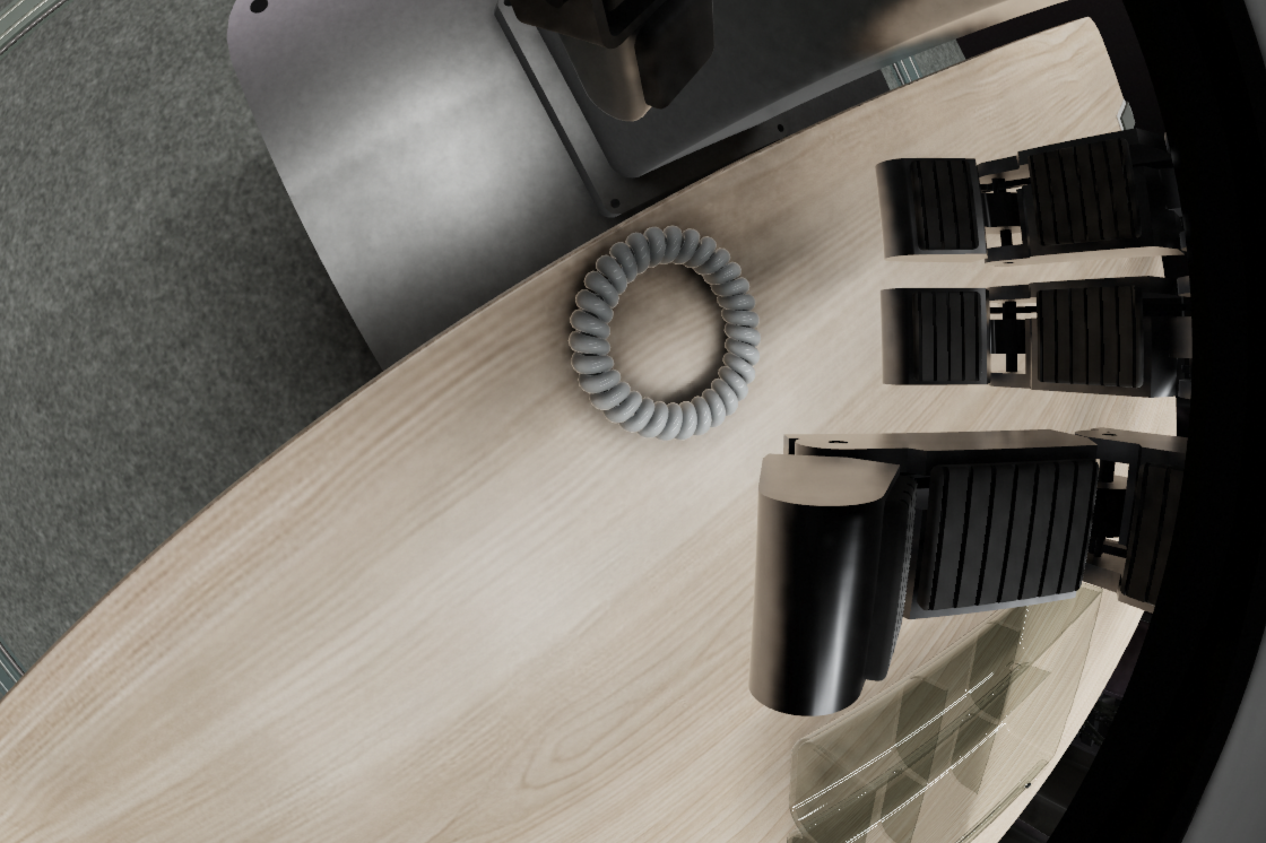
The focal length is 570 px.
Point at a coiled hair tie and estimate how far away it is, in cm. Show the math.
Pixel: (631, 409)
Opposite edges: (664, 229), (664, 440)
Size in pixels = 440 - 229 = 211 px
Real size ≈ 5.2 cm
Distance from the camera = focal length * real size / size in pixels = 570 * 5.2 / 211 = 14.0 cm
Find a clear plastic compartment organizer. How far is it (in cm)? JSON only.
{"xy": [901, 781], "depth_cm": 19.9}
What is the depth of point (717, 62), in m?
0.222
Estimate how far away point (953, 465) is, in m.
0.069
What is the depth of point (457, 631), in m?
0.127
